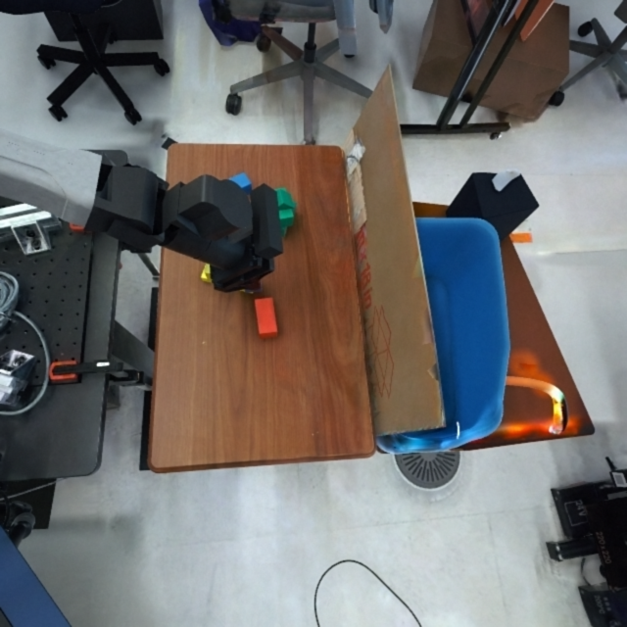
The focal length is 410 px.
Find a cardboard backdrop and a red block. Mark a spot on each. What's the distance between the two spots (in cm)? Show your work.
Cardboard backdrop: at (404, 319), depth ~ 60.5 cm
Red block: at (267, 314), depth ~ 66.1 cm
Gap in the image plane ~ 20.8 cm
Depth gap = 66.1 - 60.5 = 5.6 cm
Straight-line distance = sqrt(gap in the image plane**2 + depth gap**2) = sqrt(20.8**2 + 5.6**2) = 21.5 cm
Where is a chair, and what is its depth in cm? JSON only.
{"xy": [556, 101], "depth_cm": 192.2}
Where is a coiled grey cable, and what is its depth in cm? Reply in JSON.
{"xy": [5, 294], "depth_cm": 65.4}
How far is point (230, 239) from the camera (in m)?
0.532
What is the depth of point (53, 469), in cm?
61.0
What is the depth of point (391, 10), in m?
1.311
